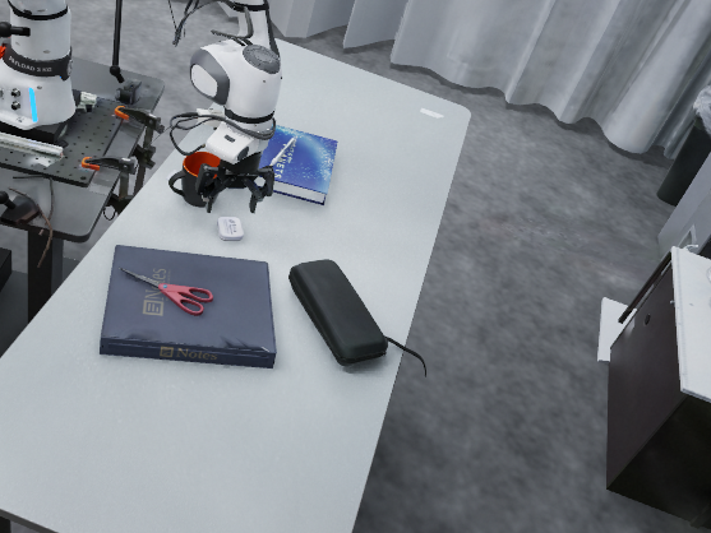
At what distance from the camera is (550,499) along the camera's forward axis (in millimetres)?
2299

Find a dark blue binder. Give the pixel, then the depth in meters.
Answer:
(139, 316), 1.352 meters

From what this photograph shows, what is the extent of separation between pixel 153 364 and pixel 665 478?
62.40 inches

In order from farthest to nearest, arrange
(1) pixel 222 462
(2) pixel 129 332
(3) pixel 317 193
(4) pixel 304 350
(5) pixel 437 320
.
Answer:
(5) pixel 437 320 > (3) pixel 317 193 > (4) pixel 304 350 > (2) pixel 129 332 > (1) pixel 222 462

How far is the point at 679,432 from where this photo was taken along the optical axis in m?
2.166

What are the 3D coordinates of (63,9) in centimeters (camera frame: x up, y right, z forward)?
(47.9, -54.5, 146.0)

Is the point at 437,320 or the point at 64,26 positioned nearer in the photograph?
the point at 64,26

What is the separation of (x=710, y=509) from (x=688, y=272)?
0.668 m

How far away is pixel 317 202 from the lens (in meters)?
1.744

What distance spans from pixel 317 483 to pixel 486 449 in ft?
3.967

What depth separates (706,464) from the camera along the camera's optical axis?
7.269ft

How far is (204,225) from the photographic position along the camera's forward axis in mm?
1603

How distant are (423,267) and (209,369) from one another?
1.768ft

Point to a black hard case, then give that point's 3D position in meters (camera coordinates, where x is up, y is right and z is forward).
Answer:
[351, 343], at (-0.133, -0.007, 1.402)

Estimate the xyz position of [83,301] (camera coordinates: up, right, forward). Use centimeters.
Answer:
(-6.1, -47.2, 138.2)

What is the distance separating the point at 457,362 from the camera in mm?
2579

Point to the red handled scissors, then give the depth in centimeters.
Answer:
[170, 290], 141.4 centimeters

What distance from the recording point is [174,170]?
5.579 feet

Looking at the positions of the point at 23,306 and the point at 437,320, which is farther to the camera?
the point at 437,320

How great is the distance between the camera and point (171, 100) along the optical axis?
10.517 feet
